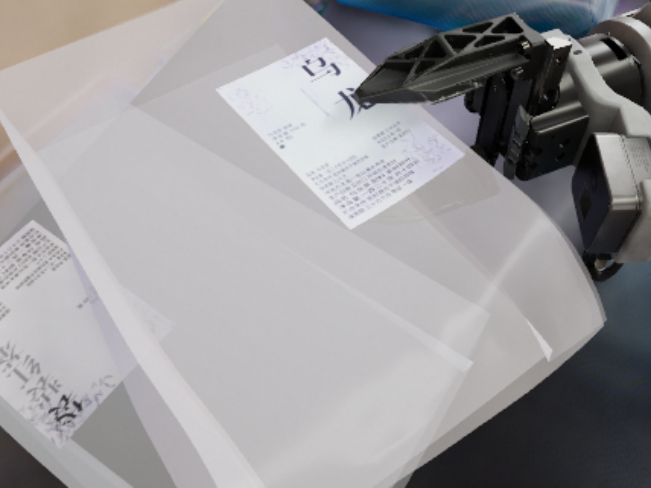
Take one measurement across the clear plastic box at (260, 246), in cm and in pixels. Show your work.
Actual span ≈ 16.7 cm
Edges: (98, 323), (469, 148)
Span in the image = √((469 − 98)² + (323 − 148)²) = 410 px
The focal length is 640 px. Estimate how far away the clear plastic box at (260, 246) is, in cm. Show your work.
Distance from the camera = focal length × actual span ÷ span in the image = 640 × 16.7 ÷ 410 = 26.1 cm
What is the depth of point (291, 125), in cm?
27.7
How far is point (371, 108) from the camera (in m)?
0.28
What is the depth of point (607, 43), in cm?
32.6
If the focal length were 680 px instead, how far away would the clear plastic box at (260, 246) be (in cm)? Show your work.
Distance from the camera = focal length × actual span ÷ span in the image = 680 × 16.7 ÷ 410 = 27.7 cm
